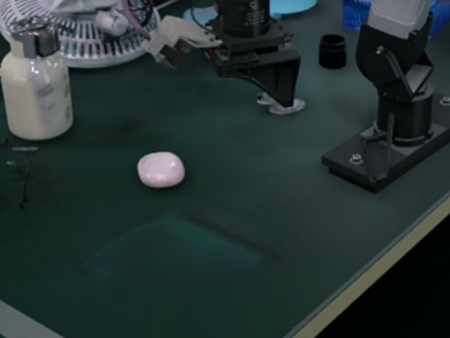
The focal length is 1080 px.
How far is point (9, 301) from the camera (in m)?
1.013
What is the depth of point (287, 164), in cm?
123.6
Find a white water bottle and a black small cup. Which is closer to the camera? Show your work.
White water bottle: pixel (34, 98), depth: about 122.4 cm
Black small cup: pixel (329, 44), depth: about 142.3 cm
Compare the depths: 122.4 < 142.3
Closer: white water bottle
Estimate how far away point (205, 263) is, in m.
1.074
